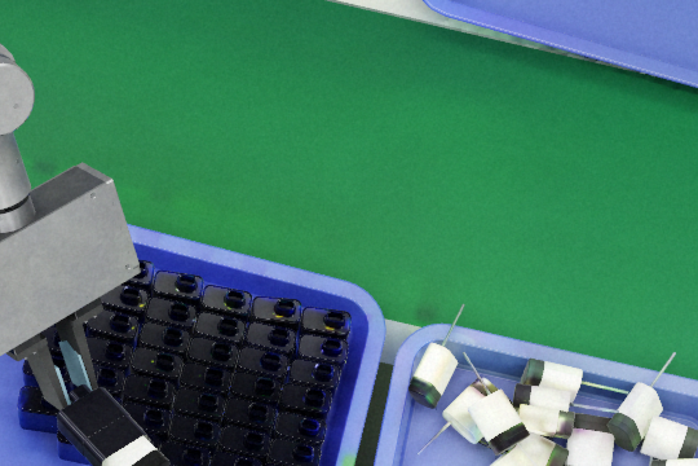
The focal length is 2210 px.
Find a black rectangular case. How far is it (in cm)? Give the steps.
Location: (102, 426)
Endpoints: (74, 446), (120, 405)
Size in the image = sqrt((120 - 74)^2 + (446 - 405)^2) = 62 px
Physical size: about 4.5 cm
Distance = focal length * physical size / size in the image = 2210 * 4.5 / 62 = 160.4 cm
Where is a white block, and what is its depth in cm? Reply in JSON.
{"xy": [674, 443], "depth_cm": 193.9}
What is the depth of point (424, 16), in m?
2.112
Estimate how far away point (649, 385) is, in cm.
195.8
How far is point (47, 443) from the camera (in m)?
1.920
